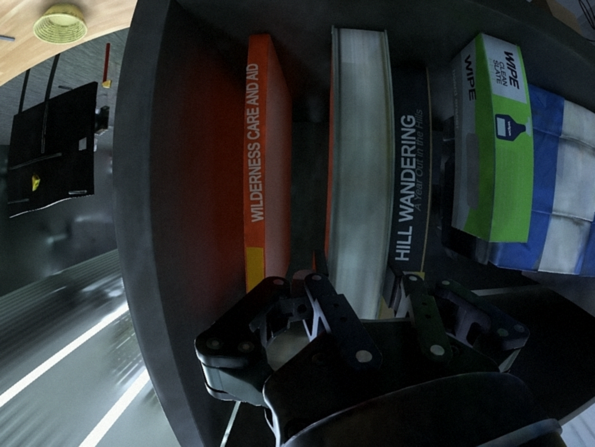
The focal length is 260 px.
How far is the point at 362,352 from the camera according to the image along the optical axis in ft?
0.23

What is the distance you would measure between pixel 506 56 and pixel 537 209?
0.14 m

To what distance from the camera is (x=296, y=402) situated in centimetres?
5.8

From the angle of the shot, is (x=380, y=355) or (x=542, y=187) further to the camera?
(x=542, y=187)

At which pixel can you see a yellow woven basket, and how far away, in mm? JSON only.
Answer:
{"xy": [80, 32], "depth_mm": 478}

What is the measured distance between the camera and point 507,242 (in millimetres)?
177

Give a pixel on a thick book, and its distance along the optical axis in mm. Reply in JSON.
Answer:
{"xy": [365, 204], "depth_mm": 140}

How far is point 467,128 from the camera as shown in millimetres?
139

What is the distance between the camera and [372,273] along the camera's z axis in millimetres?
145

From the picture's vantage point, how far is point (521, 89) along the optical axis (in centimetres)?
10.0

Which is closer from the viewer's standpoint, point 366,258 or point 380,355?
point 380,355

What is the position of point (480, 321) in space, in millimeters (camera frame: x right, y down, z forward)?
(83, 45, 90)

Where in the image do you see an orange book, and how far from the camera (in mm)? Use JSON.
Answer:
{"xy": [257, 197], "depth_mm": 156}

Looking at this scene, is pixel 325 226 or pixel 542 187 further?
pixel 325 226

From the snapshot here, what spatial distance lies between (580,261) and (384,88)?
0.28 meters

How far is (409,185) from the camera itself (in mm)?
188

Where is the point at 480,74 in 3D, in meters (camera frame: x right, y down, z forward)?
(0.112, -0.092, 0.111)

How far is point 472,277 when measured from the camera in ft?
1.48

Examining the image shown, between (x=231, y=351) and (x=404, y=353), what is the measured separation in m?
0.06

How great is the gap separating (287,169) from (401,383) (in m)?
0.25
